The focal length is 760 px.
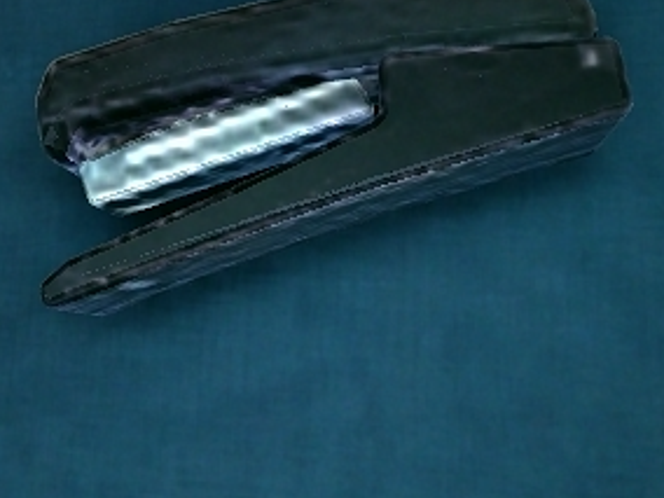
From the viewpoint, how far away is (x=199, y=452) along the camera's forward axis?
17.1cm

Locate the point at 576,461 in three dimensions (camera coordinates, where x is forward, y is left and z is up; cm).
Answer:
(16.3, -4.8, -4.2)

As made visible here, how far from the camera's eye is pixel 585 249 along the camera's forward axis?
16.9 cm

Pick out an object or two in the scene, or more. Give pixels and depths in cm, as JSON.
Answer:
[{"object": "stapler", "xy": [279, 94], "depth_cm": 15.8}]

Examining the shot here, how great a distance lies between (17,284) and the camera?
0.182 meters

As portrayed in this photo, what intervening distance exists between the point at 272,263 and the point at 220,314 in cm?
1.7

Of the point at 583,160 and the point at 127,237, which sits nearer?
the point at 127,237

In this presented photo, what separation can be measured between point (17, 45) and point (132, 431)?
0.105 meters

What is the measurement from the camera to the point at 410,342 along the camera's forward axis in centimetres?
17.0

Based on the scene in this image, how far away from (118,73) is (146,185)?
25mm

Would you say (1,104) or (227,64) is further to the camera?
(1,104)

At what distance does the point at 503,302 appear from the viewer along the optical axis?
0.169 meters

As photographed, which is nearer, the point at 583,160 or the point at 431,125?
the point at 431,125

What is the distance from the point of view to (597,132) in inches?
5.90

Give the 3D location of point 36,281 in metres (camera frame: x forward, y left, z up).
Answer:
(0.181, 0.073, -0.008)

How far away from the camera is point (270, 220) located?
0.479 ft

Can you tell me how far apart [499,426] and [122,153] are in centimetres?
9.8

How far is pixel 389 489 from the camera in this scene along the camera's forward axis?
16.6 centimetres
